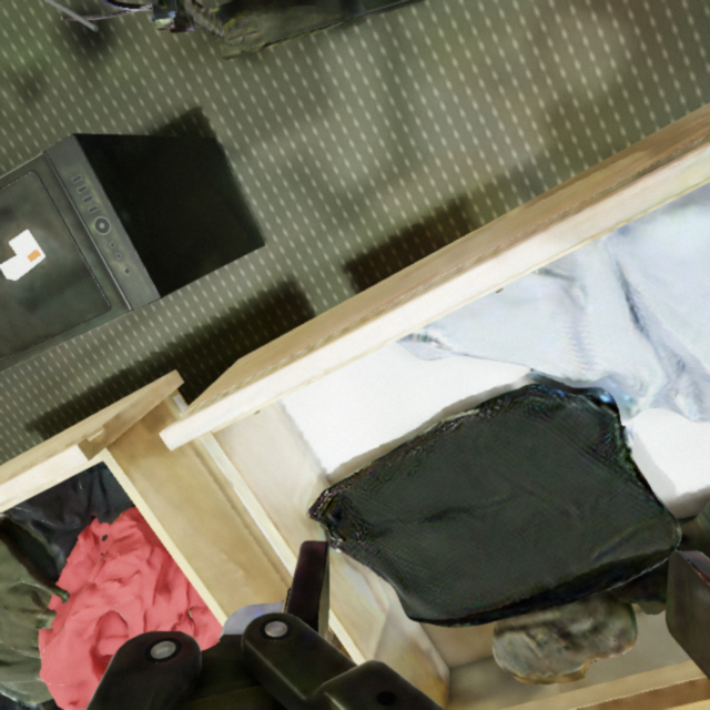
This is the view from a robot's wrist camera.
Query: Give me the range from the camera to the crumpled grey-brown cloth at (595, 635). Answer in centimeters. Number only.
Result: 59.7
Query: Give me the range from the camera to the black folded clothing at (586, 511). Answer in centimeters. Number only.
Result: 60.0
Query: Give me the range from the camera to the computer at (153, 194). Answer in centimeters. Number only.
Result: 86.5
Query: Give me the range from the camera to the spot at (83, 406). Answer in centimeters. Number only.
Result: 143.2
